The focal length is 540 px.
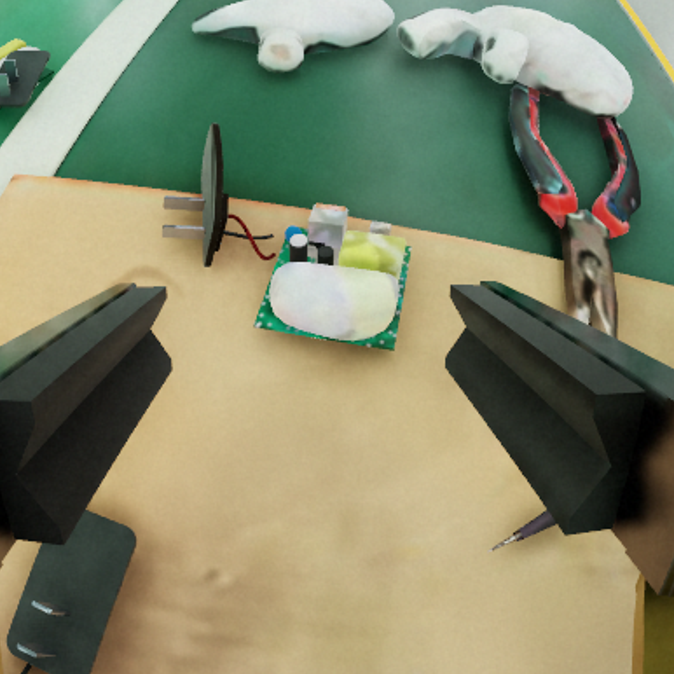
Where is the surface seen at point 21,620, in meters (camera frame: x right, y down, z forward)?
(-0.086, 0.079, 0.118)

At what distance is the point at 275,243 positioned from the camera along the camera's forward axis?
19.9cm

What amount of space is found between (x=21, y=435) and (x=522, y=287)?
186 mm

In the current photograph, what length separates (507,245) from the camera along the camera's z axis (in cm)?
21.8

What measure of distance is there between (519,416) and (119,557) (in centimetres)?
11.1

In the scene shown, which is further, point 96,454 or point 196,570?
point 196,570

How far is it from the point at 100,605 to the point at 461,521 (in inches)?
4.21

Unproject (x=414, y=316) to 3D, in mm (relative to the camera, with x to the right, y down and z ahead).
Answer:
(27, -7, 190)

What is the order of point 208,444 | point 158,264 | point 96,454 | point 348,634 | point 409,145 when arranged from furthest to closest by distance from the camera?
point 409,145, point 158,264, point 208,444, point 348,634, point 96,454

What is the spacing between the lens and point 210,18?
0.268 m

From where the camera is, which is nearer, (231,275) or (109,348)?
(109,348)

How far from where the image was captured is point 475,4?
0.346 m

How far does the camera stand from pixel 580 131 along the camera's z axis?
272 mm

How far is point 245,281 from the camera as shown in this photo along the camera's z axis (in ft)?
0.621

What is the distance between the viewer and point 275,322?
0.178 metres

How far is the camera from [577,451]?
6.9 centimetres

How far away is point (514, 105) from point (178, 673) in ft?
0.939

